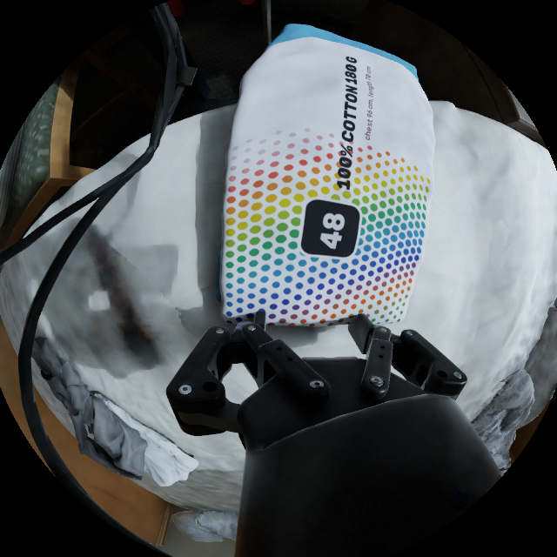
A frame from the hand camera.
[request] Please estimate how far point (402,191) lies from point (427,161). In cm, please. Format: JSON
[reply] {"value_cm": 4.6}
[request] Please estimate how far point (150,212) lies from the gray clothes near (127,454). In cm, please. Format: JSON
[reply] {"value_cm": 38.1}
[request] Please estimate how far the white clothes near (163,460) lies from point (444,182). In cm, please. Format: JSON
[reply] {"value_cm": 61.5}
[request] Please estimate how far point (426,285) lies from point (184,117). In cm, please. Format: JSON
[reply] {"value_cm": 102.2}
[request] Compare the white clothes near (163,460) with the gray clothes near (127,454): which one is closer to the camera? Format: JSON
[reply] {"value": "gray clothes"}
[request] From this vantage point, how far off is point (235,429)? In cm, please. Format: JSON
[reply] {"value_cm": 6.3}
